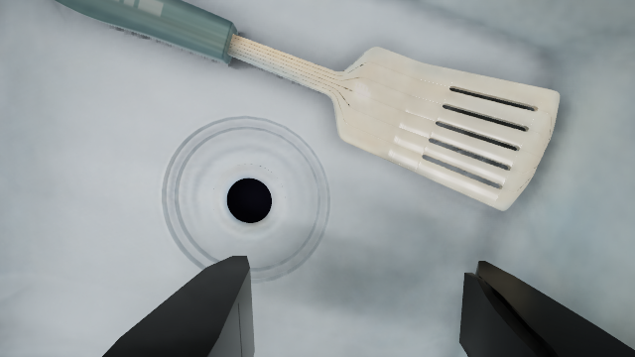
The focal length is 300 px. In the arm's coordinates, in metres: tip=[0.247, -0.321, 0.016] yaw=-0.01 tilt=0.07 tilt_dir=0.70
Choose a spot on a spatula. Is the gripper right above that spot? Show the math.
Spatula: pixel (387, 84)
Where the gripper would land: (337, 241)
Gap right in the picture ~ 0.017 m
Gap up in the picture ~ 0.061 m
Picture right, in the arm's axes = (cos(yaw), sin(yaw)) = (cos(-0.01), sin(-0.01)) = (1.000, -0.010)
Picture up, in the arm's axes = (-sin(yaw), cos(yaw)) = (0.010, 1.000)
Move = gap right * picture right + gap up * picture up = 0.017 * (1.000, -0.010) + 0.061 * (0.010, 1.000) = (0.018, 0.061) m
Goal = tip + move = (0.247, -0.321) + (0.018, 0.061) = (0.265, -0.260) m
Distance to move = sqrt(0.018**2 + 0.061**2) = 0.064 m
Lined up (within 0.02 m)? 0.064 >= 0.02, so no
